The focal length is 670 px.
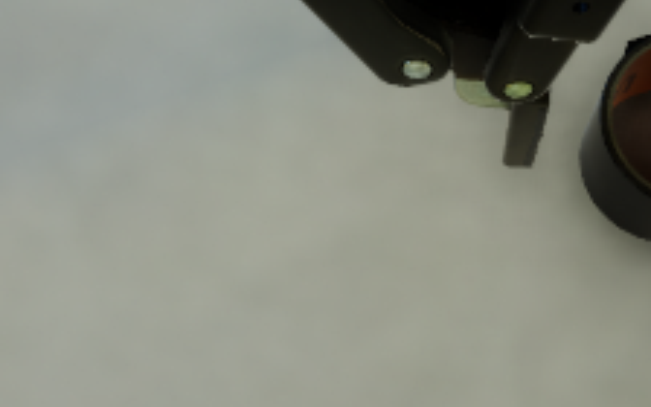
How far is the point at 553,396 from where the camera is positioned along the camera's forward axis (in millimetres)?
163

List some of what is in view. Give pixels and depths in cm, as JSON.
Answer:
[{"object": "small black tape roll", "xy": [600, 175], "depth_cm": 16.5}]

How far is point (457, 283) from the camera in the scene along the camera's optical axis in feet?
0.581

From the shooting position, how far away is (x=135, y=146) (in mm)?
208

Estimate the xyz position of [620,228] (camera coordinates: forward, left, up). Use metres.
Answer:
(0.173, -0.081, -0.006)

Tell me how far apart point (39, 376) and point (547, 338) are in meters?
0.137

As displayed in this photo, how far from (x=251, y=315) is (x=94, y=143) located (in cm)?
7.0

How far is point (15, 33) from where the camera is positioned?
227 millimetres

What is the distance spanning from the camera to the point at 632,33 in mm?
192

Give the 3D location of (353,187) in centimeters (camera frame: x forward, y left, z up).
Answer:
(19.2, -0.9, 0.4)

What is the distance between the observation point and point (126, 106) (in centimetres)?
21.2

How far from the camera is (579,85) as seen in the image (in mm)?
190

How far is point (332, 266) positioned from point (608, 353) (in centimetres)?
7.8

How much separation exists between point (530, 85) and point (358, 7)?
0.115 feet

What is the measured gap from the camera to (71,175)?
0.208 meters
